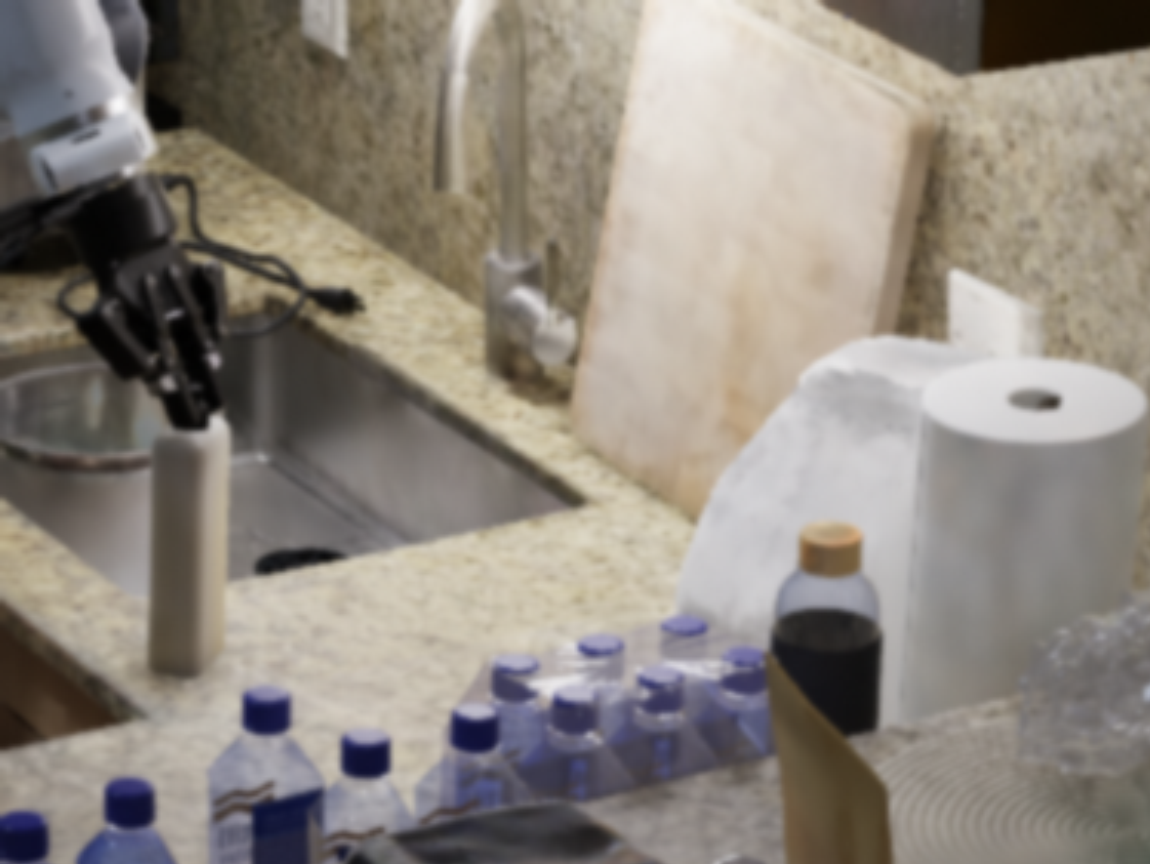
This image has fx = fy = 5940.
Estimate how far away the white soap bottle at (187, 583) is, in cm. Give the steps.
Physical size: about 18.4 cm
Opposite edges: (185, 678), (191, 430)
Apparent size = sqrt((191 - 185)^2 + (678 - 430)^2) = 248 px
Depth = focal length * physical size / apparent size = 5940 * 18.4 / 248 = 440.7 cm
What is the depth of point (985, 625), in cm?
399.4
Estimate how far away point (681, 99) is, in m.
4.51
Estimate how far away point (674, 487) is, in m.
4.52
